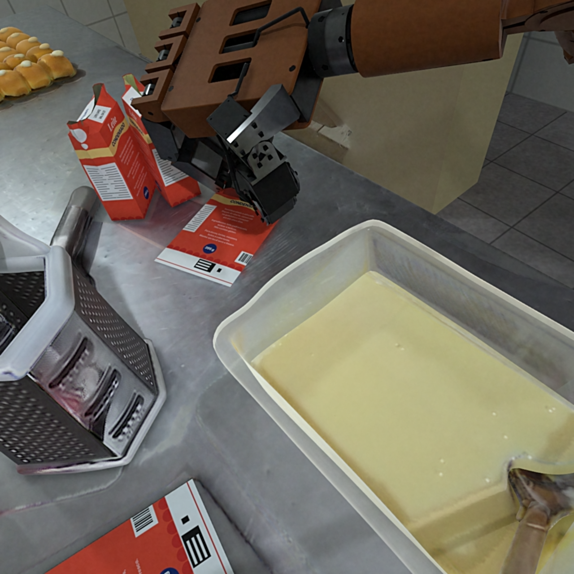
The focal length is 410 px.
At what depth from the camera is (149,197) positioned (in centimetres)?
54.3

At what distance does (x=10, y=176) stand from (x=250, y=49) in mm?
497

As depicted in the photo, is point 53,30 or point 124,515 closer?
point 124,515

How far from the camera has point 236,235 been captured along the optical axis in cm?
48.4

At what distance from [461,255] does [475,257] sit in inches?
0.54

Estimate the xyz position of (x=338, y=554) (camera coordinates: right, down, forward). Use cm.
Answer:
(3.5, 18.0, 27.8)

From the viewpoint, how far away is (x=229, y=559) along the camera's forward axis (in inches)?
11.12

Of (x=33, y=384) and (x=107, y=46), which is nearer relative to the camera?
(x=33, y=384)

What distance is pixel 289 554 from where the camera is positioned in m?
0.281

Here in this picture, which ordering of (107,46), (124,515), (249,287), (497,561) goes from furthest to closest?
(107,46) → (249,287) → (124,515) → (497,561)

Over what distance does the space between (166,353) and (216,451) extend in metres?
0.110

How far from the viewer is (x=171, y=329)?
41.1cm

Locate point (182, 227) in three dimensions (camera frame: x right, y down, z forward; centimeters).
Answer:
(-12.9, -7.4, 50.9)

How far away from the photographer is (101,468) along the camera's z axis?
12.82 inches

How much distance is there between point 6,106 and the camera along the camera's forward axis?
781 millimetres

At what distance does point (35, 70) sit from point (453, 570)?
988 mm

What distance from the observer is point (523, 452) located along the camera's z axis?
0.276 m

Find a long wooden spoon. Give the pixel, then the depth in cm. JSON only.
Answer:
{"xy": [538, 516], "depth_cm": 23.2}
